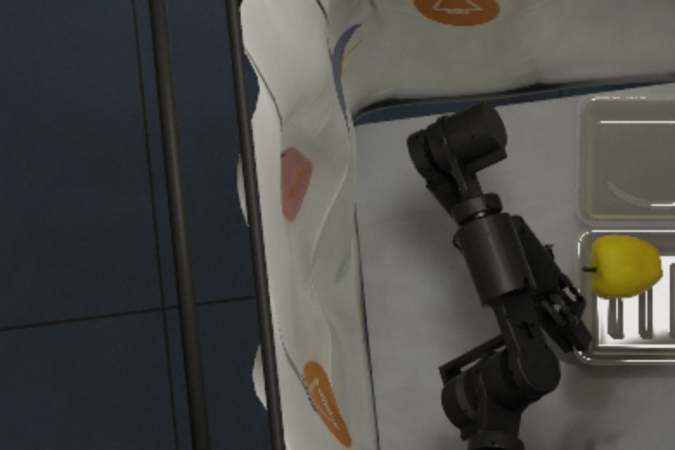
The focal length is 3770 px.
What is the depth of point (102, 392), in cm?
536.4
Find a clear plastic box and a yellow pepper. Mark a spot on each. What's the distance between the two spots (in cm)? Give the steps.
Clear plastic box: at (663, 187), depth ~ 458.8 cm
Yellow pepper: at (610, 255), depth ~ 450.8 cm
Difference in the image plane ~ 10.7 cm
Depth difference = 458.8 - 450.8 = 8.0 cm
Total distance = sqrt(difference in the image plane**2 + depth difference**2) = sqrt(10.7**2 + 8.0**2) = 13.4 cm
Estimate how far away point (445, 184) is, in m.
4.32
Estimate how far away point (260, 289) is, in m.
3.58
